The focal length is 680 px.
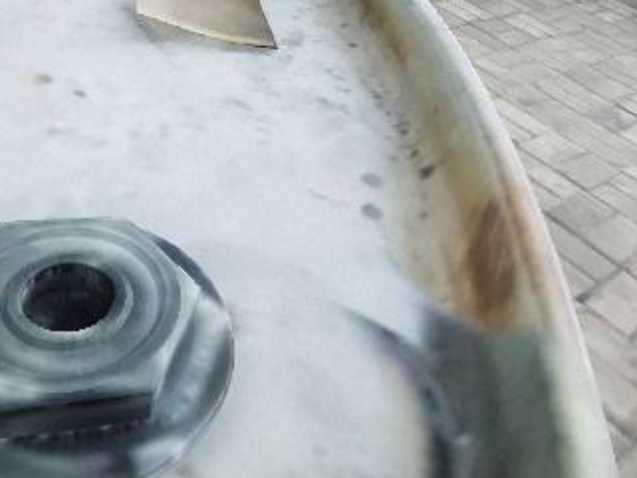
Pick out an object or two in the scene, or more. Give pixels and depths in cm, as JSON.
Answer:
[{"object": "dark grey hex nut", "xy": [4, 375], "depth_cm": 6.1}]

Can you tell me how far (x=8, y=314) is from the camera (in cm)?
6.6

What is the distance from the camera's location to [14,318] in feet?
0.217

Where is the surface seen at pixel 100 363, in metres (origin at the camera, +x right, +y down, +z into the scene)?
(-0.022, 0.012, 0.066)

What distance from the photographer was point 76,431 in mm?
65

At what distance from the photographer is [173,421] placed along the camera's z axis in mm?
68

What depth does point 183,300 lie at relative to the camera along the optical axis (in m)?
0.073

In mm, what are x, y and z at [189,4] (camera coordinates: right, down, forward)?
(-34, -55, 152)

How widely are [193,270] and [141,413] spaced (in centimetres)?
2.1

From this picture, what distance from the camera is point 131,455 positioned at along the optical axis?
0.065 metres

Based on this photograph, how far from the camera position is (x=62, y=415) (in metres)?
0.063

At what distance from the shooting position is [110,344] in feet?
0.222
